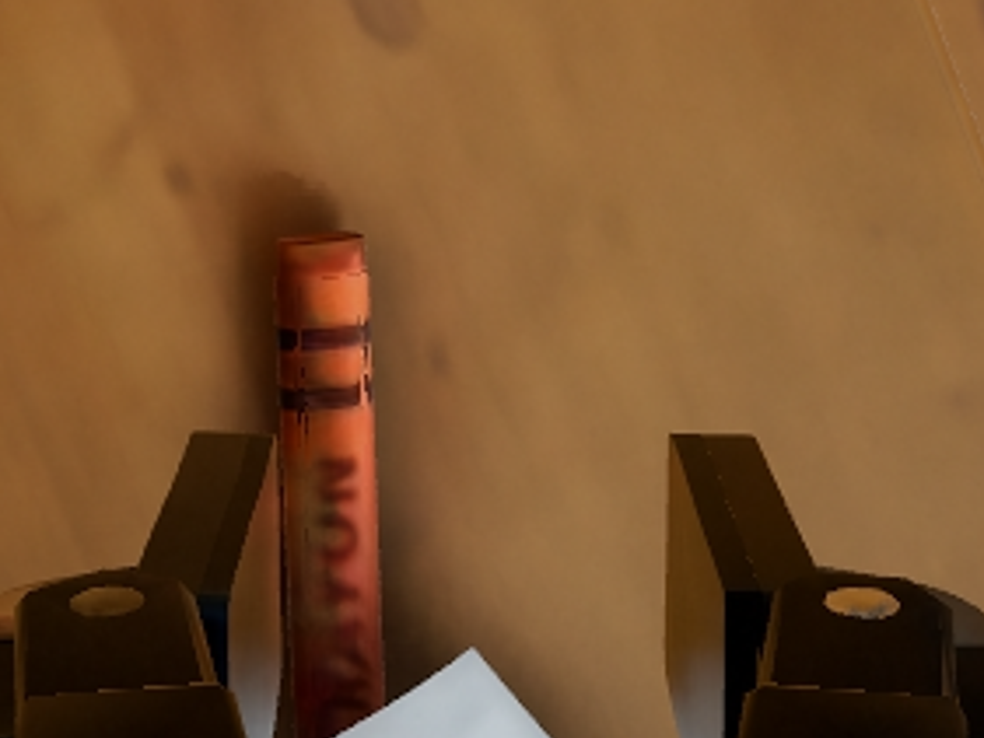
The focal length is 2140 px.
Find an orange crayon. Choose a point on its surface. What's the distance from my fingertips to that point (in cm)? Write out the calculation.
Where the fingertips would meet: pixel (474, 545), depth ≈ 18.5 cm
Orange crayon: pixel (320, 341), depth ≈ 22.6 cm
Ahead = object depth - fingertip depth = 22.6 - 18.5 = 4.1 cm
Right of the fingertips ≈ -1.6 cm
Down from the fingertips ≈ -1.3 cm
Straight-line distance = sqrt(ahead^2 + right^2 + down^2) = sqrt(4.1^2 + (-1.6)^2 + (-1.3)^2) = 4.6 cm
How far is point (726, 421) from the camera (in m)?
0.235
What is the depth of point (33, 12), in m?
0.231
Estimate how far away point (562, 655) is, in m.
0.239
